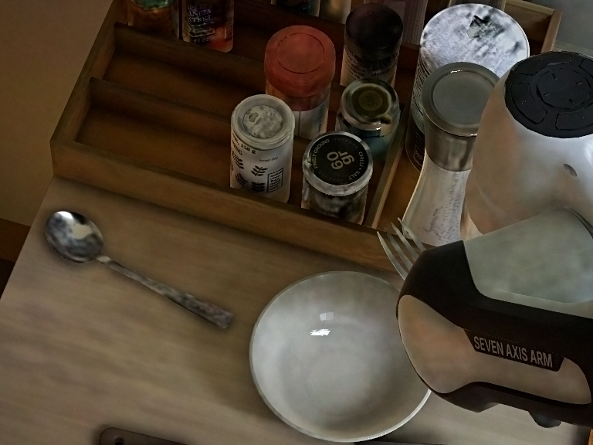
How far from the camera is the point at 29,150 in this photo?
2783 millimetres

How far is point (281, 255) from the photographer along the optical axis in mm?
1651

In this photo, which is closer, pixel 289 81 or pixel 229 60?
pixel 289 81

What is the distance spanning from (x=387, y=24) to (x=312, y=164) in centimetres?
14.0

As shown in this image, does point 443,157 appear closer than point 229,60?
Yes

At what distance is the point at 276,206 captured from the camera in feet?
5.294

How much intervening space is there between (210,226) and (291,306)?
4.75 inches

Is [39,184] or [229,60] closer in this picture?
[229,60]

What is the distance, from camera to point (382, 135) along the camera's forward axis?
163.0 centimetres

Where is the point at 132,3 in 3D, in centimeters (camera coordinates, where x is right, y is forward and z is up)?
(-13.5, 168.0, 18.1)

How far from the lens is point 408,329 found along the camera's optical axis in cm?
118.1

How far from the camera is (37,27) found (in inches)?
113.64

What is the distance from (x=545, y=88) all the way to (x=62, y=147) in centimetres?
56.3

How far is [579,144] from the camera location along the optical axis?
1.168 meters

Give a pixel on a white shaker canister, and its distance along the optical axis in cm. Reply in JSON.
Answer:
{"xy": [265, 129], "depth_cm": 157.2}

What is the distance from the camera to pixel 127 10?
1.715 meters

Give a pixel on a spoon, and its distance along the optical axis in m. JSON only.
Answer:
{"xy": [77, 236], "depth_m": 1.649}

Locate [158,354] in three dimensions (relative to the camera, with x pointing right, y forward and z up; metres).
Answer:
(-0.108, 1.601, -0.104)

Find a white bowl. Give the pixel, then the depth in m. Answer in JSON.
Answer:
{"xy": [354, 356], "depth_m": 1.600}
